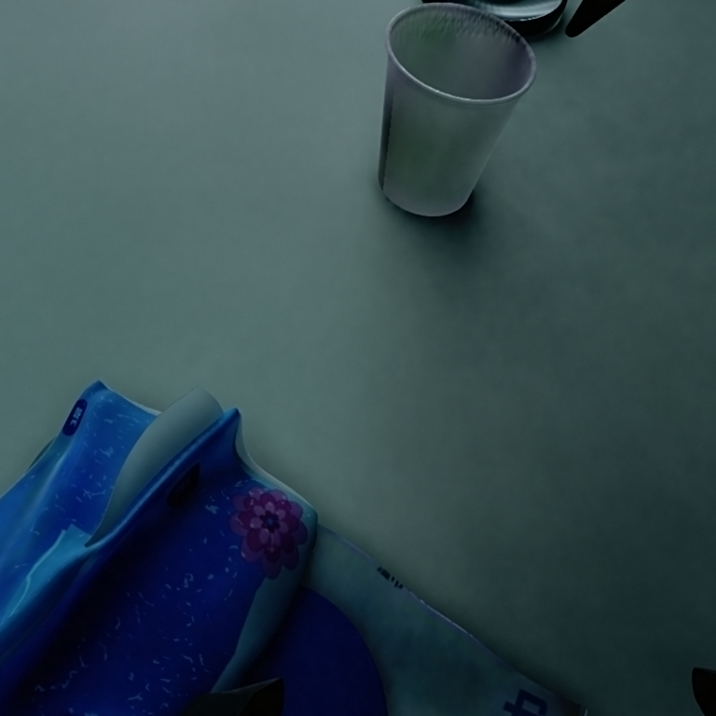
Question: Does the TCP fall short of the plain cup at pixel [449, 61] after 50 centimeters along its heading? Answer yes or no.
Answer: No

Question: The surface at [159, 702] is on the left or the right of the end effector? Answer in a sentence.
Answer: The lateral correction needed for the surface at [159, 702] is to the left.

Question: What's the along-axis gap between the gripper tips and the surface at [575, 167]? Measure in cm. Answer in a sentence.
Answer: Projected onto the approach axis, the distance from the fingertips to the surface at [575, 167] comes to 26.8 centimeters.

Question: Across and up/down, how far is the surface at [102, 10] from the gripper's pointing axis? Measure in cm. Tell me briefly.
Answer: It's 20.9 centimeters to the left and 30.3 centimeters up.

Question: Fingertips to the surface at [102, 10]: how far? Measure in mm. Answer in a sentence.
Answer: Measured from the fingertips, the surface at [102, 10] is 443 millimeters away.

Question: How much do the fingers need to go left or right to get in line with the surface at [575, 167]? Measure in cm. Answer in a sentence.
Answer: Relative to the jaws, the side-to-side position of the surface at [575, 167] is 6.9 centimeters to the right.

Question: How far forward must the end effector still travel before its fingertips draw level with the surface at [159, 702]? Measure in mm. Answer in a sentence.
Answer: The approach-axis offset between the TCP and the surface at [159, 702] is 31 millimeters.

